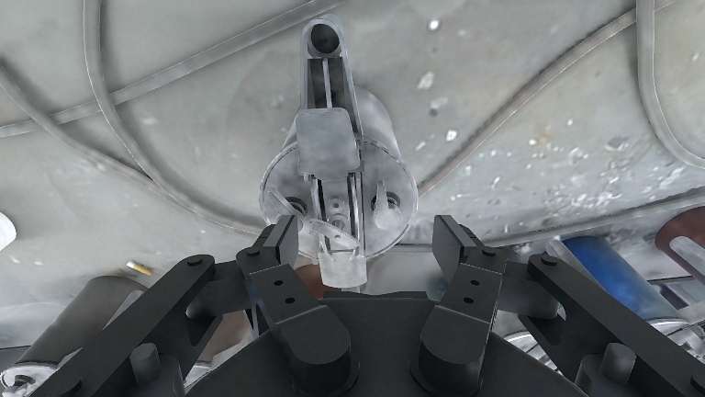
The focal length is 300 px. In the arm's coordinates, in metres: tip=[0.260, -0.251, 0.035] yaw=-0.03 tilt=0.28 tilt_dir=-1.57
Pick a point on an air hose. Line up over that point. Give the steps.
Air hose: pixel (170, 74)
Spot straight below the gripper: (361, 177)
Gap right in the image ≈ -0.177 m
Gap up in the image ≈ 0.040 m
Image right, in the arm's axes = (cos(yaw), sin(yaw)) = (cos(-0.03), sin(-0.03)) = (1.000, -0.030)
Image up, in the arm's axes = (-sin(yaw), cos(yaw)) = (0.030, 1.000)
Move = gap right × image right + gap up × image up = -0.177 × (1.000, -0.030) + 0.040 × (0.030, 1.000) = (-0.176, 0.045) m
New position = tip + move = (0.260, -0.251) + (-0.176, 0.045) = (0.084, -0.206) m
Length of the move = √((-0.176)² + 0.045²) = 0.182 m
Lined up before moving (within 0.02 m)? 0.182 ≥ 0.02, so no
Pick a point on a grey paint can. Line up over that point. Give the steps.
Grey paint can: pixel (343, 215)
Spot straight below the gripper: (361, 177)
Gap right in the image ≈ -0.012 m
Gap up in the image ≈ -0.019 m
Image right, in the arm's axes = (cos(yaw), sin(yaw)) = (cos(-0.03), sin(-0.03)) = (1.000, -0.030)
Image up, in the arm's axes = (-sin(yaw), cos(yaw)) = (0.030, 1.000)
Move = gap right × image right + gap up × image up = -0.012 × (1.000, -0.030) + (-0.019) × (0.030, 1.000) = (-0.013, -0.019) m
New position = tip + move = (0.260, -0.251) + (-0.013, -0.019) = (0.247, -0.270) m
Length of the move = √((-0.013)² + (-0.019)²) = 0.023 m
Lined up before moving (within 0.02 m)? 0.023 ≥ 0.02, so no
